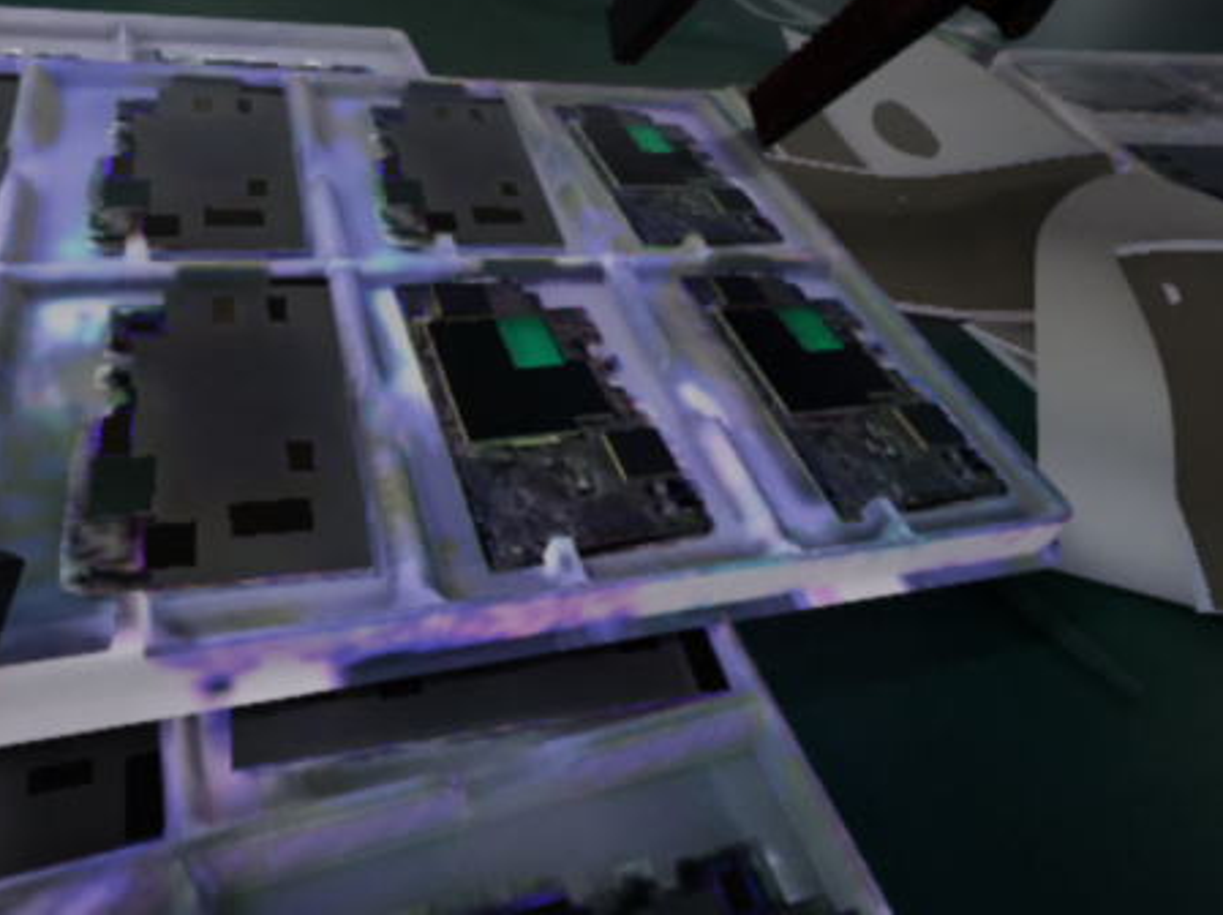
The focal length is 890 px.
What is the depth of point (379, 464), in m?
0.185
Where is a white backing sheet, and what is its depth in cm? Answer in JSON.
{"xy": [1093, 349], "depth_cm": 31.2}
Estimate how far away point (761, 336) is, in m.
0.248
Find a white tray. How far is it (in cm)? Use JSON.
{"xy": [243, 831], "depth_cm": 14.0}
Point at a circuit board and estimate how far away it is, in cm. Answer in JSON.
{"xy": [448, 164], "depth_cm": 28.3}
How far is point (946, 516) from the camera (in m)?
0.214
